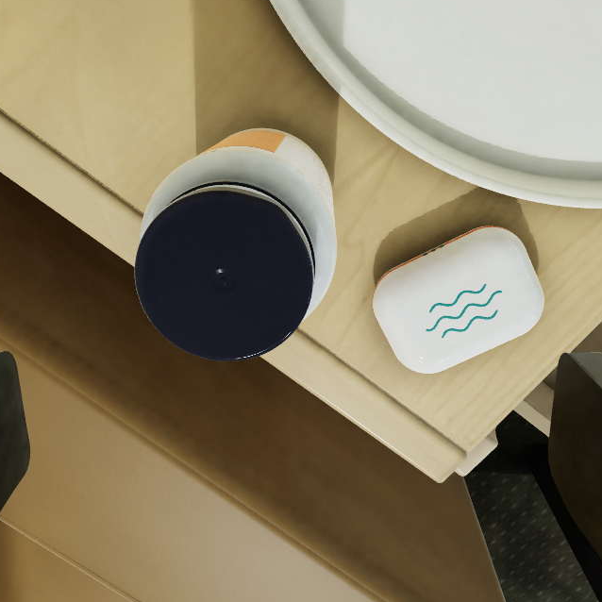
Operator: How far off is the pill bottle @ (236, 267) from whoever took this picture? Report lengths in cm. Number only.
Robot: 13.6
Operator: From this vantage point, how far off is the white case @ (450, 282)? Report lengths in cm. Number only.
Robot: 22.3
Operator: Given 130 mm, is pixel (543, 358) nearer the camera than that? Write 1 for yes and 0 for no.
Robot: 0
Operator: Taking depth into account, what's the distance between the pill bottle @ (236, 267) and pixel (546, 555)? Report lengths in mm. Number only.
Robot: 1227
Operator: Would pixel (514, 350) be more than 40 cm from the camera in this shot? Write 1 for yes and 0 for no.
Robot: 0
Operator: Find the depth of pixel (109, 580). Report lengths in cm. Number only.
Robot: 34.4
